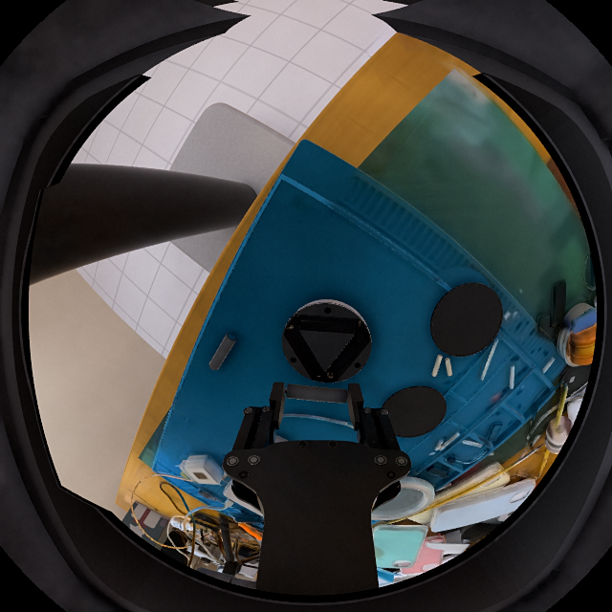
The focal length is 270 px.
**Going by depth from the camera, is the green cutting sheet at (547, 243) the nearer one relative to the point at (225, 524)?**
Yes

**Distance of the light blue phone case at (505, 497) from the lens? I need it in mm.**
Somewhere near 239 millimetres.

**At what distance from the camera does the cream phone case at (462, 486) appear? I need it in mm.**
Estimated at 254 millimetres.

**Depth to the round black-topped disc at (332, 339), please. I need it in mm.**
Depth: 190 millimetres.

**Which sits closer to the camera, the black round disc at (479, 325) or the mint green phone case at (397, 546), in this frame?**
Closer: the black round disc

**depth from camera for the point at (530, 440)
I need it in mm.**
228 millimetres from the camera.

